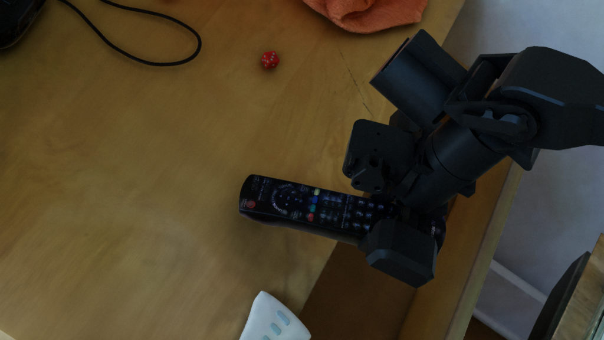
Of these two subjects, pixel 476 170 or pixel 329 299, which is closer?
pixel 476 170

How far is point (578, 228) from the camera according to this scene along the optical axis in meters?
1.533

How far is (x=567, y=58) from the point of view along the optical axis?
0.613m

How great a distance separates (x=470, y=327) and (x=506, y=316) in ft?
0.275

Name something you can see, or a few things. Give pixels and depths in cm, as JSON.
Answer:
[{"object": "black remote control", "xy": [304, 200], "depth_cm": 80.3}, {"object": "black cable", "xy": [177, 21], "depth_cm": 91.3}]

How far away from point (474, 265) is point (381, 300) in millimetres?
176

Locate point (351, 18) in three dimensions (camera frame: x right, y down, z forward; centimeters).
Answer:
(6.5, -19.9, 103.2)

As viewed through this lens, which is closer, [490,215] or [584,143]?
[584,143]

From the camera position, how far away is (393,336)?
1089mm

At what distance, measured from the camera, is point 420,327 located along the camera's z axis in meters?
1.025

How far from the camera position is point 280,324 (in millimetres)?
767

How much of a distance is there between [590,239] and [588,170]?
0.610ft

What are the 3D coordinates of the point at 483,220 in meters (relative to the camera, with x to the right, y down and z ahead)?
(0.243, 0.068, 1.056)

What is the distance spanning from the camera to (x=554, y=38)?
1.264m

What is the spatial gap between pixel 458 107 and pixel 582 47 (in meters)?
0.726

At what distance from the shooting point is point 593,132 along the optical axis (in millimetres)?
592

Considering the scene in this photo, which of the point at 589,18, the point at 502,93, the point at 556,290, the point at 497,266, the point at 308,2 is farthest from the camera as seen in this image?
the point at 497,266

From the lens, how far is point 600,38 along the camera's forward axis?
122.8 centimetres
